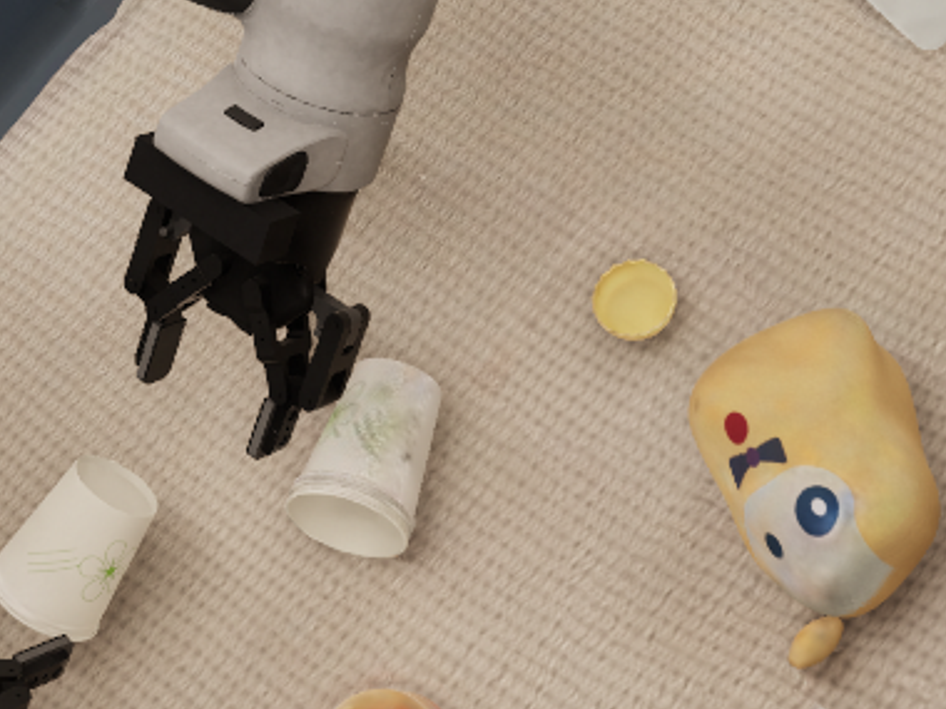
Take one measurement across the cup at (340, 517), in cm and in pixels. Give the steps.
True size ≈ 7.0 cm
Edge pixels: (286, 500), (408, 540)
Apparent size = √((408 - 286)² + (540 - 500)²) = 128 px
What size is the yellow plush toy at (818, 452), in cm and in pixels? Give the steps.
True size ≈ 15.7 cm
Edge pixels: (765, 328), (882, 601)
Apparent size = √((882 - 765)² + (601 - 328)²) = 297 px
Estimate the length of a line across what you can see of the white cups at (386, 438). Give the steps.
True size ≈ 5.8 cm
Edge pixels: (330, 418), (428, 454)
Apparent size = √((428 - 330)² + (454 - 418)²) = 104 px
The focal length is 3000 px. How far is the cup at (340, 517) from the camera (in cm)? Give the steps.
Distance from the camera = focal length × true size / apparent size = 3000 × 7.0 / 128 = 164.1 cm
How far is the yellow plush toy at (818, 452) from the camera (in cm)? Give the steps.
Distance from the camera = focal length × true size / apparent size = 3000 × 15.7 / 297 = 158.6 cm
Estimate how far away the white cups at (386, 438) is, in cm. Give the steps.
Distance from the camera = focal length × true size / apparent size = 3000 × 5.8 / 104 = 167.3 cm
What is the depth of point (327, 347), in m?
1.555
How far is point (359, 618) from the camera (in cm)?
166.4
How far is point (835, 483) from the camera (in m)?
1.542
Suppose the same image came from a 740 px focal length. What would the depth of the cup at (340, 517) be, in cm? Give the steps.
Distance from the camera = focal length × true size / apparent size = 740 × 7.0 / 128 = 40.5 cm
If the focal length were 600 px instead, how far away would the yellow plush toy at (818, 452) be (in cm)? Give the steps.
Distance from the camera = focal length × true size / apparent size = 600 × 15.7 / 297 = 31.7 cm
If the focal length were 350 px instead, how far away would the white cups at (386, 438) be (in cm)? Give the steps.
Distance from the camera = focal length × true size / apparent size = 350 × 5.8 / 104 = 19.5 cm
